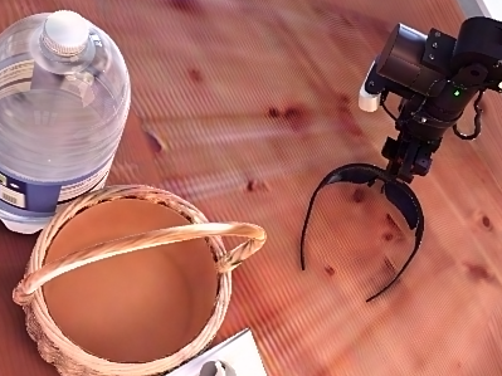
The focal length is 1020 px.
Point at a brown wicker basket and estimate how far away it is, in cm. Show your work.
Pixel: (106, 328)
Edge pixels: (37, 239), (217, 329)
Size in the image = sqrt((217 - 37)**2 + (329 - 239)**2) = 201 px
Actual size ~ 20.4 cm
Distance = focal length * actual size / size in the image = 1020 * 20.4 / 201 = 103.5 cm
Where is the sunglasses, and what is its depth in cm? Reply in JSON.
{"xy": [346, 174], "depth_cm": 131.2}
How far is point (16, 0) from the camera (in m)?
1.279
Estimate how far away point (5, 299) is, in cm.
110.6
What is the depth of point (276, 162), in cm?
130.3
